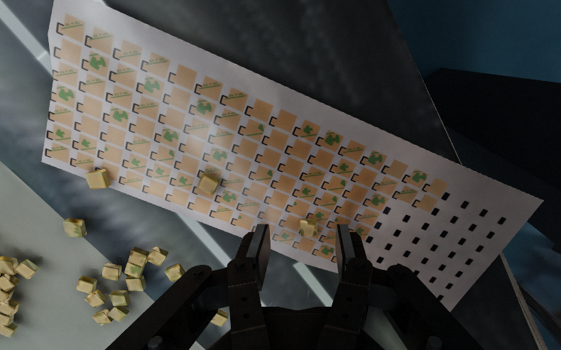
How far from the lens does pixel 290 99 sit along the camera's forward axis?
0.179 m

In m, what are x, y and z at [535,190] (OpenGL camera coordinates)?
(0.300, -0.018, -0.342)

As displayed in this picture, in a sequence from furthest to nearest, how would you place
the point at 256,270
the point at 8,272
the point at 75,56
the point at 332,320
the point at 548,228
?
the point at 548,228 → the point at 8,272 → the point at 75,56 → the point at 256,270 → the point at 332,320

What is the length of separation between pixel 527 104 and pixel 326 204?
42.6cm

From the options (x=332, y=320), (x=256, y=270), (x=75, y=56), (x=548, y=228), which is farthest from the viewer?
(x=548, y=228)

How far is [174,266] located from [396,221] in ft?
0.512

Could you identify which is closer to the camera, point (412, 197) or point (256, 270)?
point (256, 270)

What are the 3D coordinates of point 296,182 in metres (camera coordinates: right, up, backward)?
(0.011, -0.005, -0.197)

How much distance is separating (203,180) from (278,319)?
0.102 meters

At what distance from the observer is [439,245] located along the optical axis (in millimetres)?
202

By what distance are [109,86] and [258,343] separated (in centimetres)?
15.9

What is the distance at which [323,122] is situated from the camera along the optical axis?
182 millimetres

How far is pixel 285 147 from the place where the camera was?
18.9 cm

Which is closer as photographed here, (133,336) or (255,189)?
(133,336)

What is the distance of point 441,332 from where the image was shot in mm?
108

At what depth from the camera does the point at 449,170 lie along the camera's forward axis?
0.602 ft

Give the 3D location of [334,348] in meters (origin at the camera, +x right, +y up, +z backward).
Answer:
(0.018, -0.056, -0.098)

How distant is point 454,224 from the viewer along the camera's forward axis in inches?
7.71

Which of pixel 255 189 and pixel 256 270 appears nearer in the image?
pixel 256 270

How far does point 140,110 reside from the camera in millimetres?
191

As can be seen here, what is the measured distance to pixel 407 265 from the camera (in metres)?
0.211

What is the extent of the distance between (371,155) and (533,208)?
113mm

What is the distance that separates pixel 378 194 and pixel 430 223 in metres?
0.042
